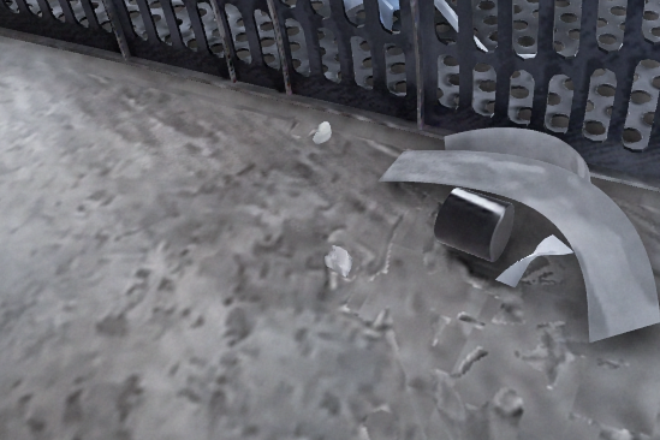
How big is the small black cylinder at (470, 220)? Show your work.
Actual span ≈ 2.8 cm
Opposite edges: (440, 209), (509, 235)
Span in the image = √((509 - 440)² + (235 - 209)²) = 74 px
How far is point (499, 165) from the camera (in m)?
0.272
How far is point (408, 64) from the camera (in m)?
0.305
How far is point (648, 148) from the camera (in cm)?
28.0
